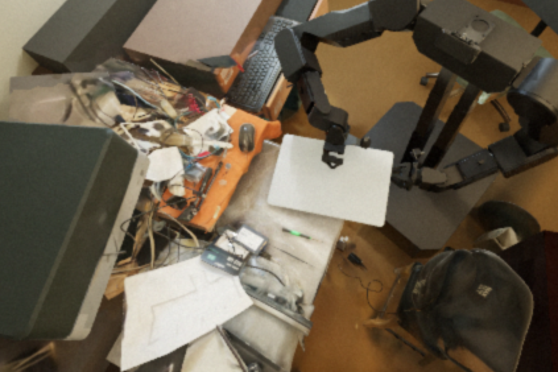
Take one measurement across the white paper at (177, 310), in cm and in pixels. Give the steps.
Real size ≈ 20.6 cm
Edges: (160, 267), (189, 341)
Apparent size = √((189 - 160)² + (341 - 267)²) = 79 px
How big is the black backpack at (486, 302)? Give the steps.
Real size ≈ 32.7 cm
Edges: (440, 349), (516, 273)
Apparent size = √((516 - 440)² + (349 - 273)²) = 107 px
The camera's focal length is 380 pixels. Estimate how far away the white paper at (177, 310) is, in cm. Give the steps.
Distance = focal length × real size / apparent size = 380 × 20.6 / 79 = 99.1 cm
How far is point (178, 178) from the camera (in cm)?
118.3
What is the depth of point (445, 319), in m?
1.105
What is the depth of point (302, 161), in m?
1.282
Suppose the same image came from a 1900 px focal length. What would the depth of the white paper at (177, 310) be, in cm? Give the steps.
Distance = focal length × real size / apparent size = 1900 × 20.6 / 79 = 495.4 cm
